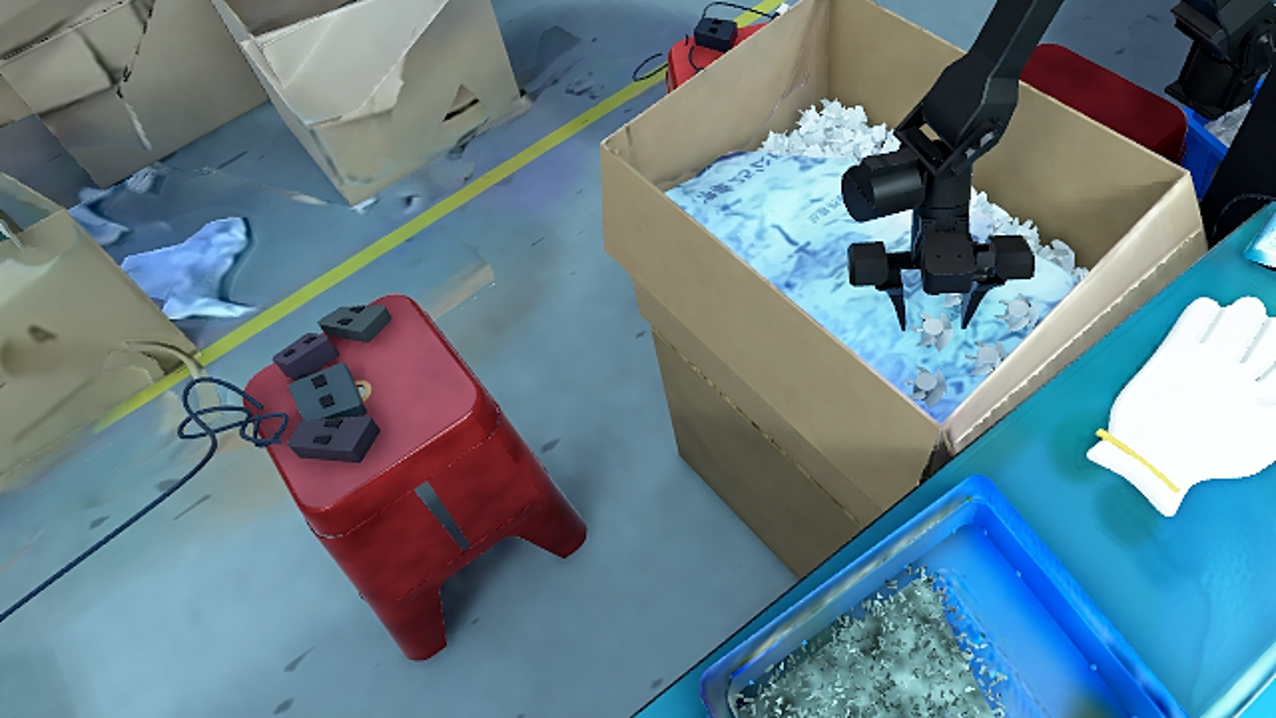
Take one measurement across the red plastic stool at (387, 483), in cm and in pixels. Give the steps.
Real size ≈ 30.1 cm
Endpoints: (316, 536), (496, 403)
Size in the image = √((496 - 316)² + (536 - 403)²) = 224 px
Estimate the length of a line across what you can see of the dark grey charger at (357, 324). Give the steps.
Real size ≈ 9.7 cm
Endpoints: (319, 324), (386, 324)
Size in the image = 386 - 319 = 67 px
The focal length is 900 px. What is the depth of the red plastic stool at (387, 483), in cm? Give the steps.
Depth = focal length · real size / size in the image = 900 · 30.1 / 224 = 120.9 cm
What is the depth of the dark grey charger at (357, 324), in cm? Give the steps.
Depth = focal length · real size / size in the image = 900 · 9.7 / 67 = 130.3 cm
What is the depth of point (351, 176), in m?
2.119
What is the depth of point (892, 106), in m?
1.223
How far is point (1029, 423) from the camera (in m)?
0.803
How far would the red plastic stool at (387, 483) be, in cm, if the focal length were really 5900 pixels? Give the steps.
Depth = focal length · real size / size in the image = 5900 · 30.1 / 224 = 792.8 cm
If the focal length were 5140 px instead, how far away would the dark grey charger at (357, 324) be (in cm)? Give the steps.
Depth = focal length · real size / size in the image = 5140 · 9.7 / 67 = 744.1 cm
